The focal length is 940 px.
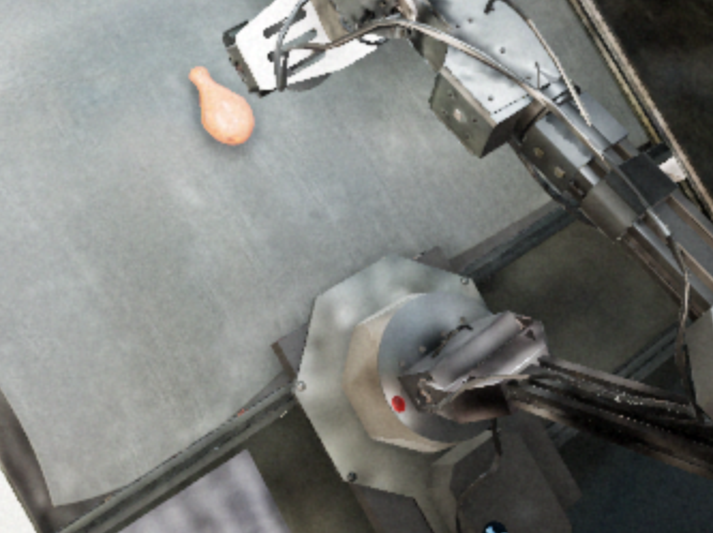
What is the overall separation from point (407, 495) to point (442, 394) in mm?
166

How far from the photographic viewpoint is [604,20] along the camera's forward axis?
40.94 inches

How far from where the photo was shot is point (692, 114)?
1.026m

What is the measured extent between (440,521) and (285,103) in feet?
1.335

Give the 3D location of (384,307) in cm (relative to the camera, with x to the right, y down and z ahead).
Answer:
(2.5, 3.6, 85.0)

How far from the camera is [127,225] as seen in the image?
822 mm

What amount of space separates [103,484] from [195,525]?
0.273 ft

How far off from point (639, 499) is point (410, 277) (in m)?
0.309

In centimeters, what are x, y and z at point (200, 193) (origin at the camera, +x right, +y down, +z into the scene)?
(-14.1, -6.6, 85.1)

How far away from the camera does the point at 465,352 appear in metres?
0.723

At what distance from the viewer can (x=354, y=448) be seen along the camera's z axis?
81.5 centimetres

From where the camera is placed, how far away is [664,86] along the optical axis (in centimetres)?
104.5

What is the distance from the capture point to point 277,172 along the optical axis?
88.2 cm

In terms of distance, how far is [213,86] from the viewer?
2.775ft

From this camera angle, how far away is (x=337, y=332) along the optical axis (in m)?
0.829

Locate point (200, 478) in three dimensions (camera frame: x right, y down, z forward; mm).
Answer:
(-131, 176, 807)

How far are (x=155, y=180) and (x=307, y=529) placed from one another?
332mm
